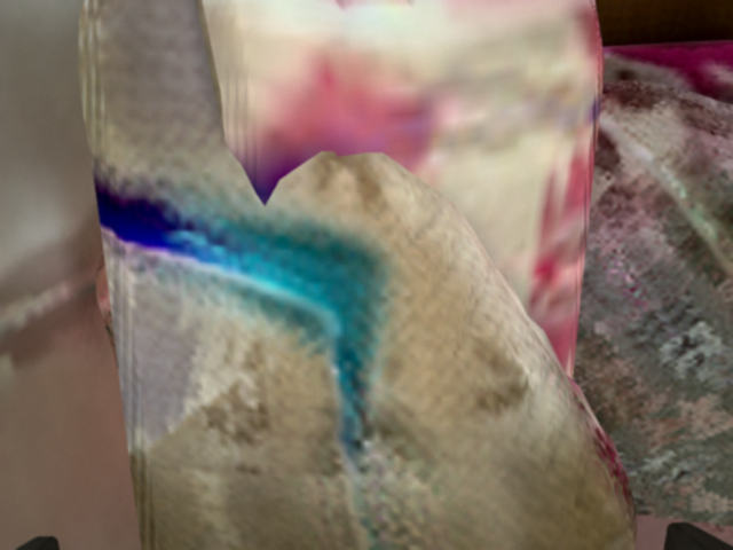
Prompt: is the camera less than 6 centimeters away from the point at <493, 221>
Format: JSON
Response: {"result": false}

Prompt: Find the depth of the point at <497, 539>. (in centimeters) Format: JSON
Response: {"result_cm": 9.9}

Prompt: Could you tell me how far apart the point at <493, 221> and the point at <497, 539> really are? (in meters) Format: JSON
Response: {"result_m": 0.047}

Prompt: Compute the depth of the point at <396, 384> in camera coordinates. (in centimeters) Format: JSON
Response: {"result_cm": 9.6}

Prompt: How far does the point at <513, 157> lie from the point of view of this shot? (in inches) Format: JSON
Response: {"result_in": 4.4}

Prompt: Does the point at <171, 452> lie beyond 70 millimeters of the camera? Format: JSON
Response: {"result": true}

